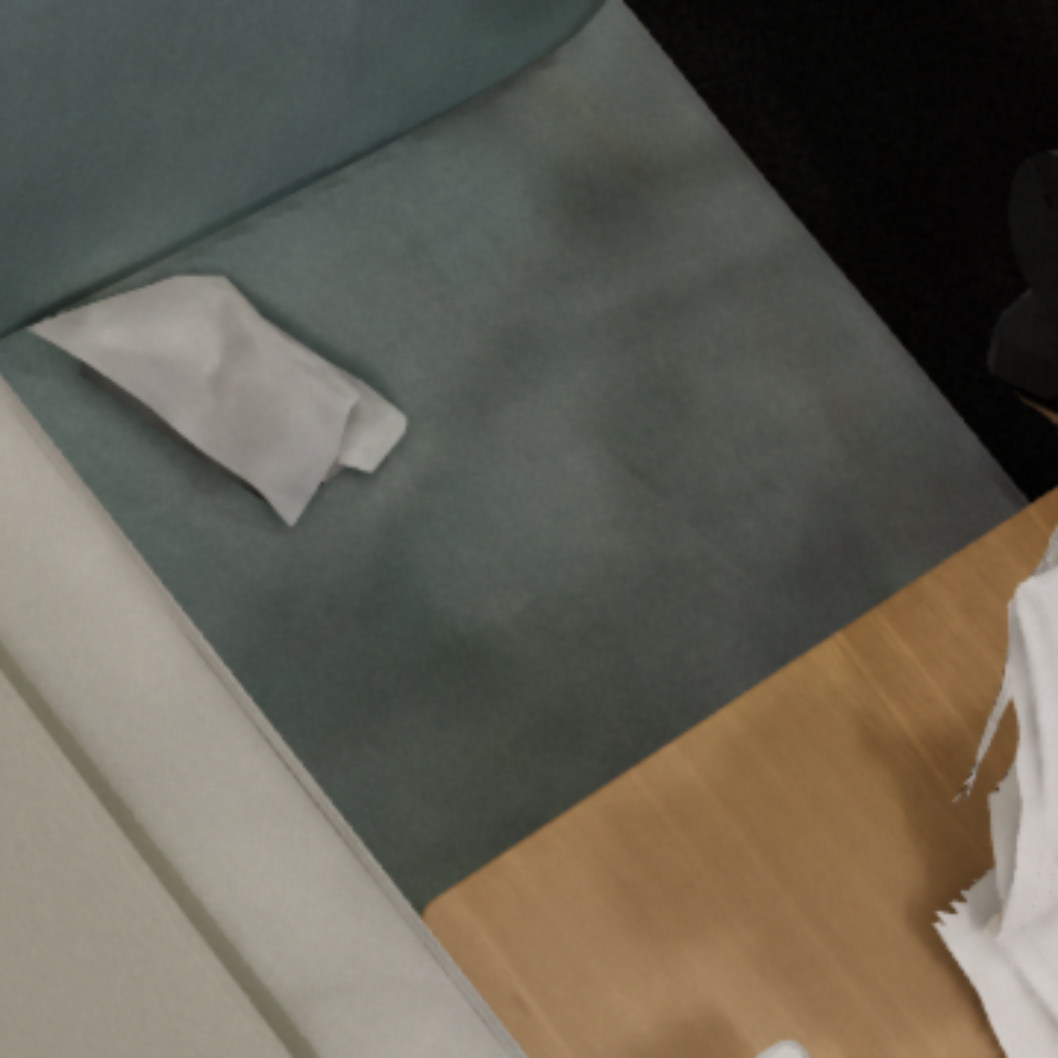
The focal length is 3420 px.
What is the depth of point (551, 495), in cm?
192.4
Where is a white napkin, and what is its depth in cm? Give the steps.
Location: (254, 409)
Edges: (170, 440), (263, 317)
Apparent size = √((263 - 170)² + (440 - 317)²) = 154 px
True size ≈ 8.9 cm
Depth = focal length × true size / apparent size = 3420 × 8.9 / 154 = 197.6 cm
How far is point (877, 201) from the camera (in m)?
2.67
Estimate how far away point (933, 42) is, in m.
2.75
